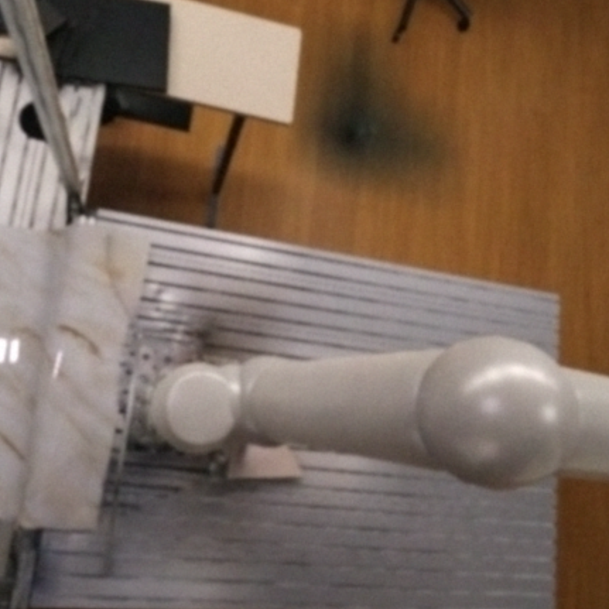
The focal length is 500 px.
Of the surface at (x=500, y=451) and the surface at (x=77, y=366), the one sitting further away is the surface at (x=77, y=366).
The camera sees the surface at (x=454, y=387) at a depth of 15 in.
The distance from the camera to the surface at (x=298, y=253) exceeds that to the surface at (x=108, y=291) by 7 in.
